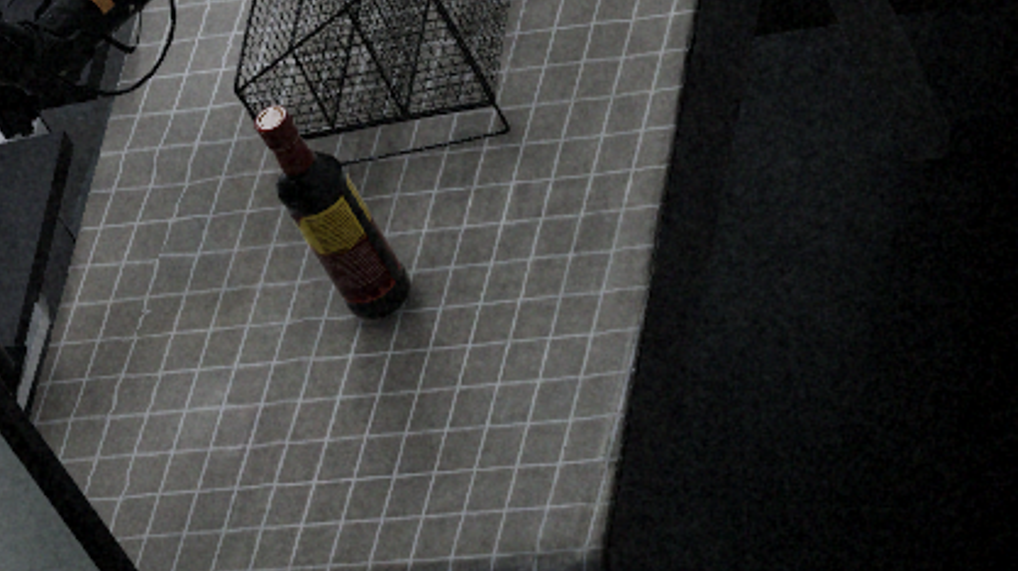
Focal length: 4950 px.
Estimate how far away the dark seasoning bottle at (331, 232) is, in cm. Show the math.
Physical size ~ 6.1 cm
Opposite edges: (310, 246), (368, 210)
Size in pixels = sqrt((368 - 310)**2 + (246 - 210)**2) = 68 px
Depth = focal length * physical size / size in pixels = 4950 * 6.1 / 68 = 444.0 cm
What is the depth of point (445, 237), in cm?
447.6
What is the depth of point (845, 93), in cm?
547.9
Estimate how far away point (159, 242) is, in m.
4.637
